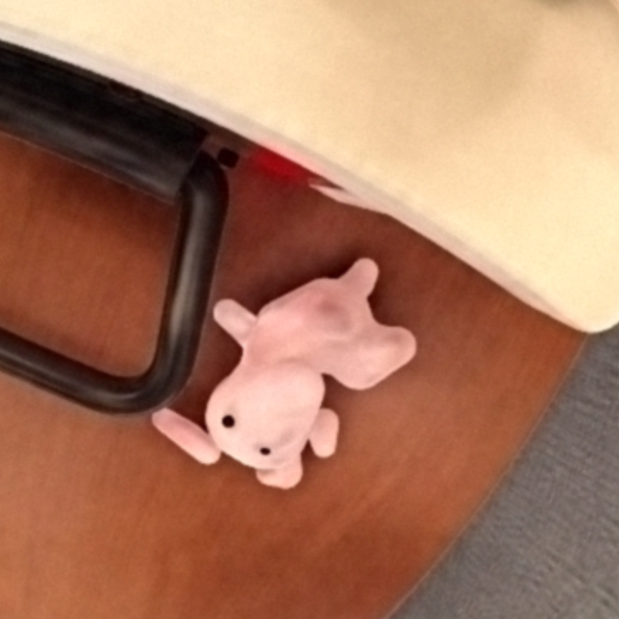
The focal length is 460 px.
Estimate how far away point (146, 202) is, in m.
0.121
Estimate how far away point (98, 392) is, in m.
0.090
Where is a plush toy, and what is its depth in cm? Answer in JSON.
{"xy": [255, 419], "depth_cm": 11.5}
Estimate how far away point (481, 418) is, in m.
0.165
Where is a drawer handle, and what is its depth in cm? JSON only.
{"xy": [23, 96], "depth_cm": 6.2}
